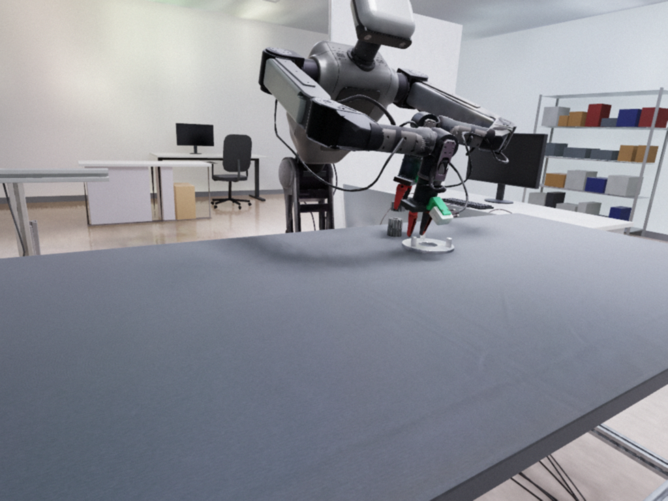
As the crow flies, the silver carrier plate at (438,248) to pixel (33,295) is 86cm.
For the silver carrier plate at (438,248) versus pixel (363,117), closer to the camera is pixel (363,117).
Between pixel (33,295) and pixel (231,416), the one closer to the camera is pixel (231,416).
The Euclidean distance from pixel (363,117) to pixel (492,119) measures 56cm.
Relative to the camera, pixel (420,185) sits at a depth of 101cm.
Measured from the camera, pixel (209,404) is 44cm away.
